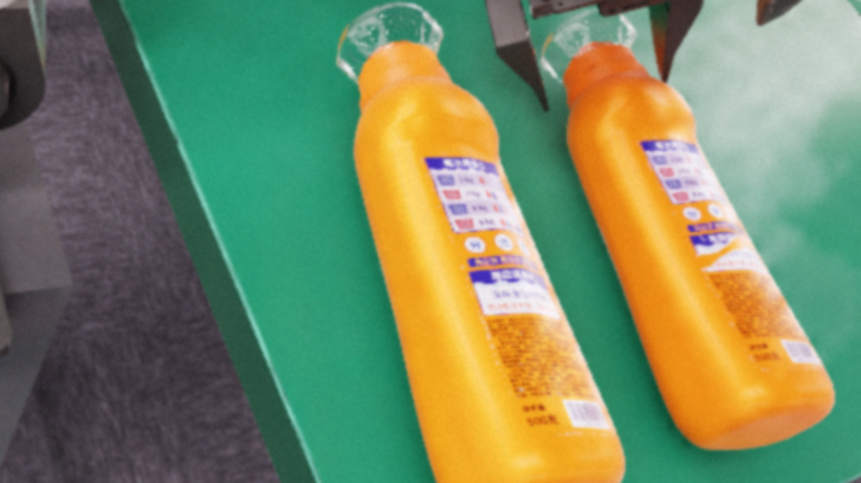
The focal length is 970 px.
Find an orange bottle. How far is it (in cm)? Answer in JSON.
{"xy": [480, 425], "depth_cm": 43.3}
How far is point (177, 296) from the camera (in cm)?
136.7
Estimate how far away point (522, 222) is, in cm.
52.0
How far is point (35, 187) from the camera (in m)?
0.483
